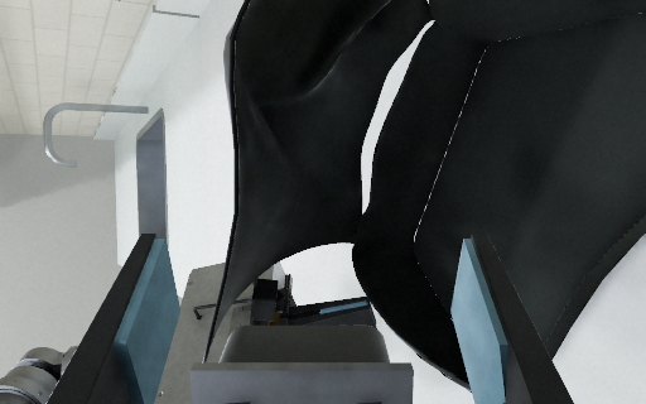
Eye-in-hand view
pixel (471, 43) forward separation from the gripper tips along the gripper's axis ... 278 mm
pixel (568, 193) from gripper fingertips ... 250 mm
axial distance tip to pixel (625, 49) ... 188 mm
